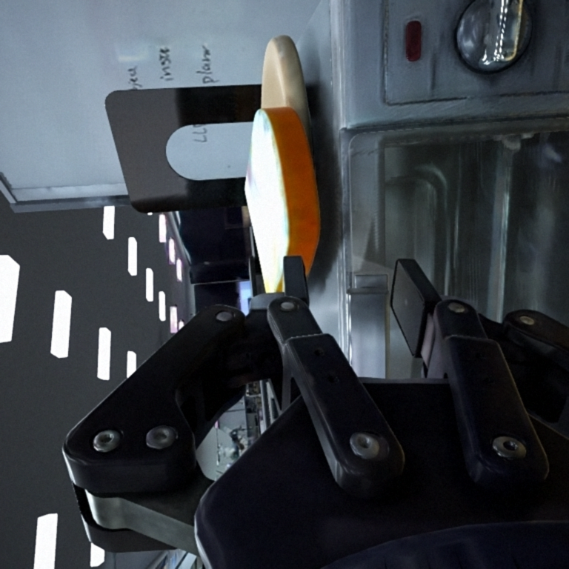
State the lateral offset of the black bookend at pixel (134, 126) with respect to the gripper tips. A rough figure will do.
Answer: 6 inches left to line up with the black bookend.
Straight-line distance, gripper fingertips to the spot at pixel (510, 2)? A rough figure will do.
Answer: Estimated at 6 inches.
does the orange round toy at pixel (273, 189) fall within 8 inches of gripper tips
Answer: Yes
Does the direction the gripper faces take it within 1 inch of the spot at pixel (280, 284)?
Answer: No
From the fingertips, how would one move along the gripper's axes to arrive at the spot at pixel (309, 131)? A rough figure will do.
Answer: You'd move 0 inches left, 1 inch up and 5 inches forward.
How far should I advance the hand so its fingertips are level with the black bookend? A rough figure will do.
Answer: Approx. 10 inches.
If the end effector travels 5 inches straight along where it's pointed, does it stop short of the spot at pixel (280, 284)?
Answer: No
